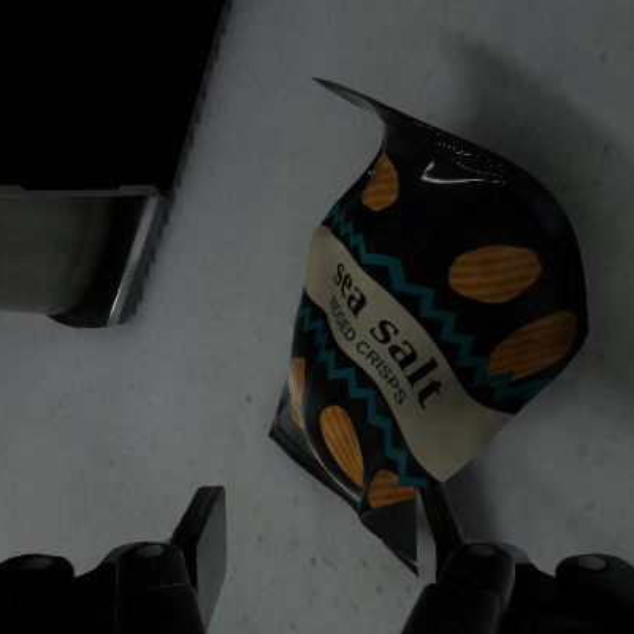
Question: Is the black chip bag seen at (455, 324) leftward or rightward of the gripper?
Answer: Right.

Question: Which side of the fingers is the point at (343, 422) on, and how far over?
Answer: 0.4 cm right.

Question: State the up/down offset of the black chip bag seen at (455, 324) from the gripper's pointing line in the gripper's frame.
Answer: 4.5 cm up.

